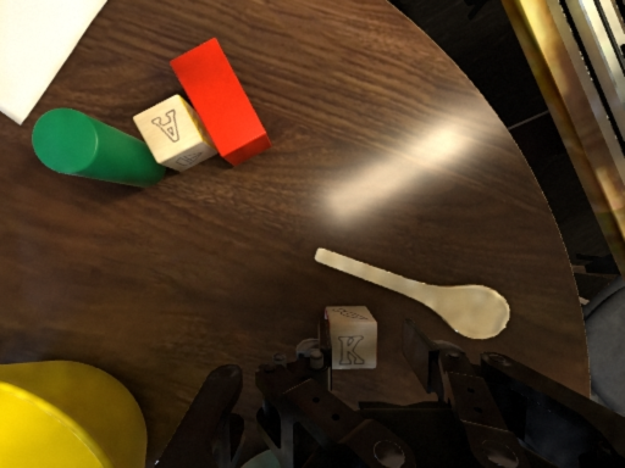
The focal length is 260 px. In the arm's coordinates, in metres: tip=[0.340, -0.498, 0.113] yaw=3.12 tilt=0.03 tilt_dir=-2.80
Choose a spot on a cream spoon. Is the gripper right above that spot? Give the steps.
Cream spoon: pixel (469, 319)
Where the gripper would land: (353, 317)
Gap right in the image ≈ 0.084 m
Gap up in the image ≈ -0.002 m
Image right, in the arm's axes = (cos(yaw), sin(yaw)) = (cos(3.12), sin(3.12)) = (-1.000, 0.022)
Image up, in the arm's axes = (-sin(yaw), cos(yaw)) = (-0.022, -1.000)
Move = gap right * image right + gap up * image up = 0.084 * (-1.000, 0.022) + (-0.002) * (-0.022, -1.000) = (-0.084, 0.004) m
New position = tip + move = (0.340, -0.498) + (-0.084, 0.004) = (0.256, -0.494) m
Distance to move = sqrt((-0.084)^2 + 0.004^2) = 0.084 m
Lined up (within 0.02 m)? 0.084 >= 0.02, so no
